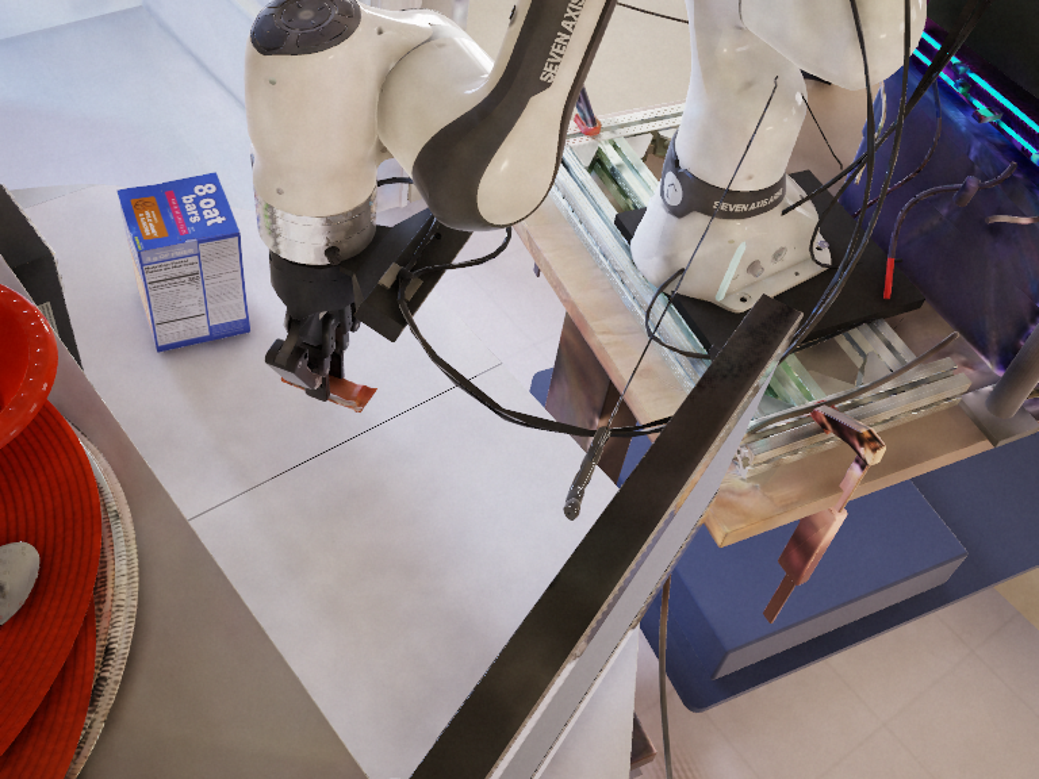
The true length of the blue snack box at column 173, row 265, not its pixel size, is 160 mm.
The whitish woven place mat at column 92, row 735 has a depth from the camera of 539 mm.
